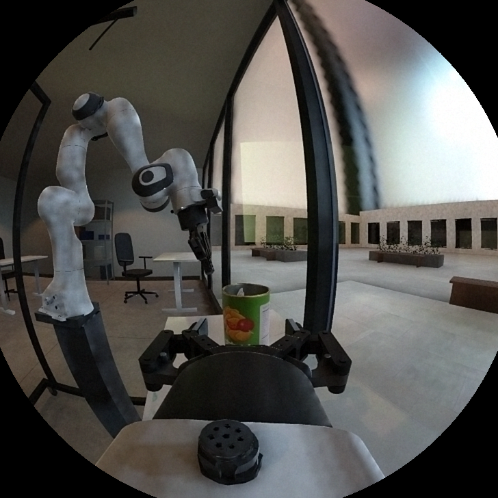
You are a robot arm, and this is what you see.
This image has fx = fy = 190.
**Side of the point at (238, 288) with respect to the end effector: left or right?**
left

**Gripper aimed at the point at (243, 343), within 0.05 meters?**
yes

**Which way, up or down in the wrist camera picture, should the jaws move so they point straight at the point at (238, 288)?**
up

